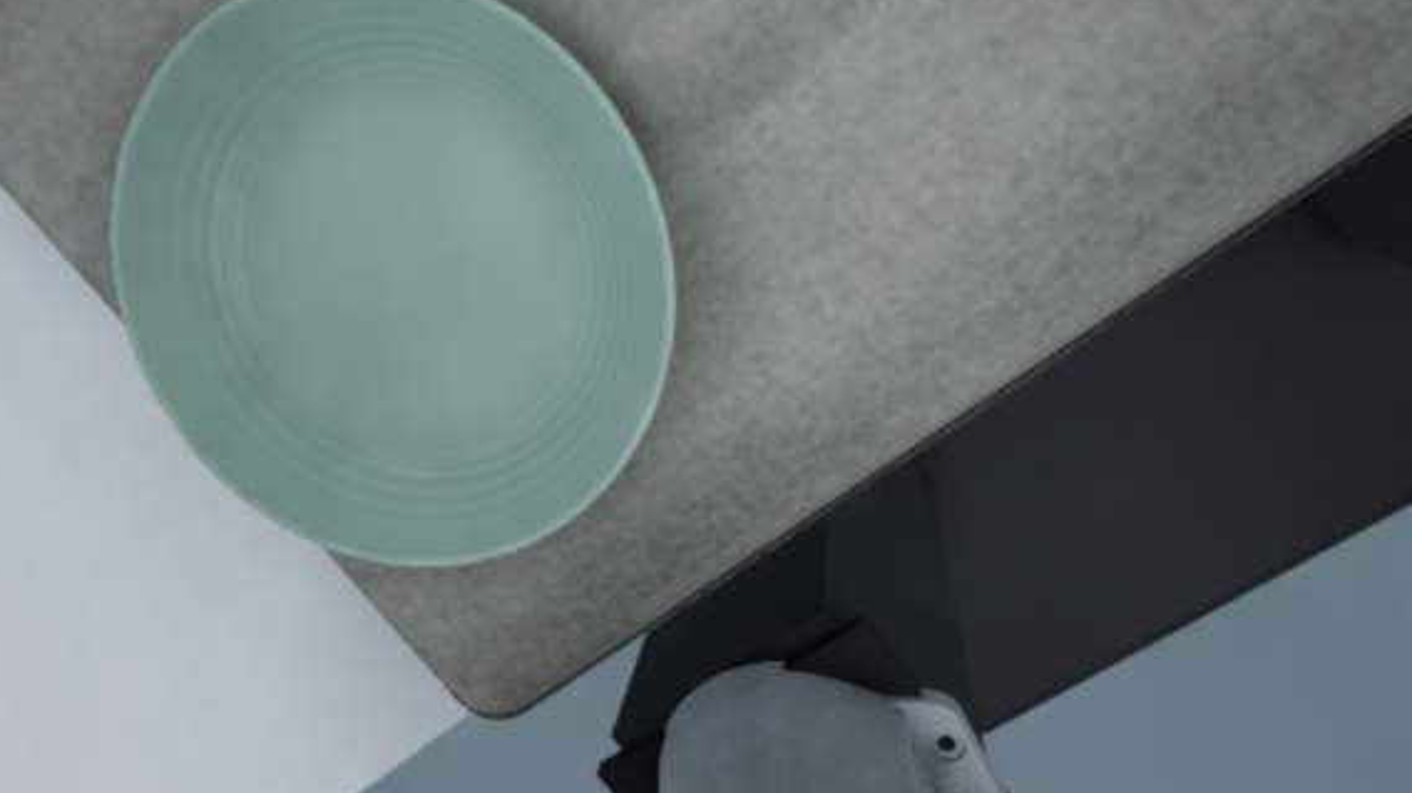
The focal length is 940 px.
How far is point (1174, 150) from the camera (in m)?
0.27
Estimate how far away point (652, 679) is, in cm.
52.3
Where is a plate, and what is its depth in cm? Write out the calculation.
Location: (451, 200)
Endpoints: (175, 47), (611, 483)
Span in pixels = sqrt((611 - 175)^2 + (483 - 47)^2) = 617 px
True span: about 19.5 cm
Depth = focal length * true span / span in pixels = 940 * 19.5 / 617 = 29.7 cm
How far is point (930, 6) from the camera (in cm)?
26.9
